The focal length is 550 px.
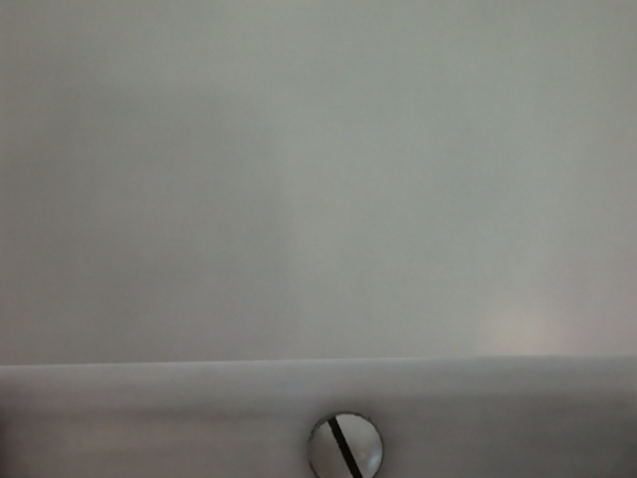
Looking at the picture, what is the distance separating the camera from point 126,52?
0.468 ft

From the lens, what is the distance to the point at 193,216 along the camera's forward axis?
0.146 m

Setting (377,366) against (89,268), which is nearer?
(377,366)

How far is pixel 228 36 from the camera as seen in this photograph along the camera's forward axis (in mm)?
145

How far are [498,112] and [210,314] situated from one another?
96mm

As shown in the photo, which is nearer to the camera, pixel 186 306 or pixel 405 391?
pixel 405 391

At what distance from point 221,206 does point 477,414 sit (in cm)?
10.6

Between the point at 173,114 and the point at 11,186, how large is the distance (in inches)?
1.77

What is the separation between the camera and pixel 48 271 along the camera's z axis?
0.143m

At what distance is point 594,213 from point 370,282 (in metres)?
0.068

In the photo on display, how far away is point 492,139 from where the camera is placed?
154 millimetres

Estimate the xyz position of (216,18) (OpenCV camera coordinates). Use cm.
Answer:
(-2.7, -5.8, 14.5)

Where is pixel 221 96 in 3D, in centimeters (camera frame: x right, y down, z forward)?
(-2.5, -3.8, 14.6)

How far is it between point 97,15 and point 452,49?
94mm

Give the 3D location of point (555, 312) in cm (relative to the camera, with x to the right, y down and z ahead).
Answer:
(6.8, 2.1, 15.8)

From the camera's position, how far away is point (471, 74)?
0.501 feet

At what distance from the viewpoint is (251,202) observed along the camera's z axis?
0.148 metres

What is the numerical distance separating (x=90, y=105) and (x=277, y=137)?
0.159 ft

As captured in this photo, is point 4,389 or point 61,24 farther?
point 61,24

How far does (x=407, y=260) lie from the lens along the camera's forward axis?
153 millimetres

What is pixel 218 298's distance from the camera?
148 millimetres
